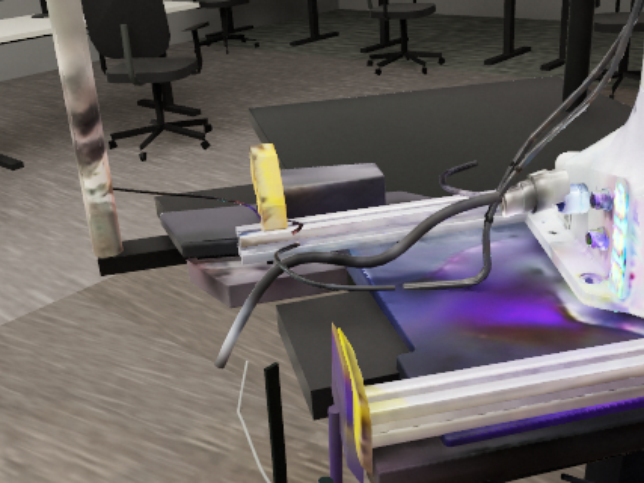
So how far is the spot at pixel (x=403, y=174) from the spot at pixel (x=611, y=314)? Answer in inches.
~15.5 inches
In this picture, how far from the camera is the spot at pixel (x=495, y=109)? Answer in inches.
~44.2 inches
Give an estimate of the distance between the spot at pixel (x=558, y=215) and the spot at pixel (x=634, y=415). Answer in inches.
~8.8 inches
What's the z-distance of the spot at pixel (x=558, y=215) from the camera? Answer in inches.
~24.8 inches
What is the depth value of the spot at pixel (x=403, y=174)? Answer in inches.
~35.1 inches
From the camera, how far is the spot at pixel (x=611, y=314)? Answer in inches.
~21.1 inches
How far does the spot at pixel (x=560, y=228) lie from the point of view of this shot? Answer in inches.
~24.3 inches
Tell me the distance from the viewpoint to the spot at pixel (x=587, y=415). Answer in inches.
~17.5 inches
